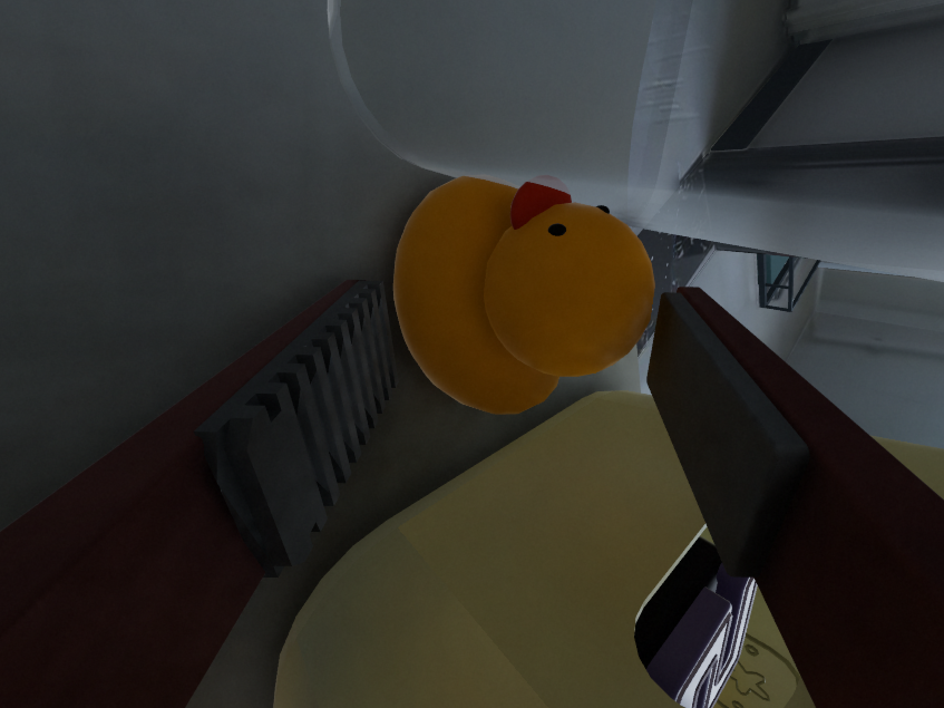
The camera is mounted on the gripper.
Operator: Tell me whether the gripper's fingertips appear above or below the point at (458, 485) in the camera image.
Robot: In the camera image, the gripper's fingertips are above the point at (458, 485).
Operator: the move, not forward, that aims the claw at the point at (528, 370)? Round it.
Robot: That's 0 cm right and 1 cm down.
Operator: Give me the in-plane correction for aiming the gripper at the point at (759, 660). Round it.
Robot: Correction is 10 cm right and 17 cm down.
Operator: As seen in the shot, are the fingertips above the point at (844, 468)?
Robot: Yes.
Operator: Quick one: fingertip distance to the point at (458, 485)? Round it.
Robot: That's about 5 cm.
